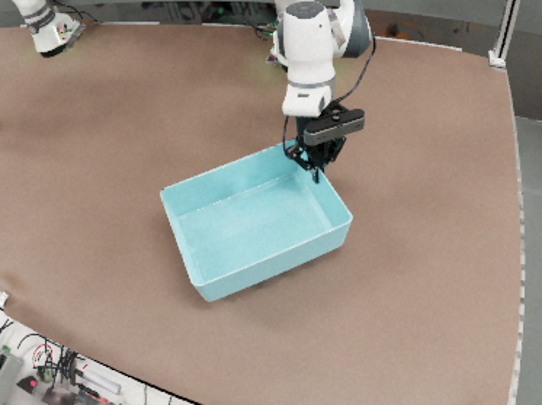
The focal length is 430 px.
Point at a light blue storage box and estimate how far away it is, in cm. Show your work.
Pixel: (273, 230)
Endpoints: (178, 248), (332, 188)
Size in the image = sqrt((332 - 178)^2 + (248 - 188)^2) = 165 px
Actual size ≈ 33.0 cm
Distance from the camera = focal length * actual size / size in the image = 430 * 33.0 / 165 = 86.0 cm
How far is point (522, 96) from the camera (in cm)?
179.3
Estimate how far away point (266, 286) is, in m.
0.87
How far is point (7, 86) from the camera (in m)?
1.59
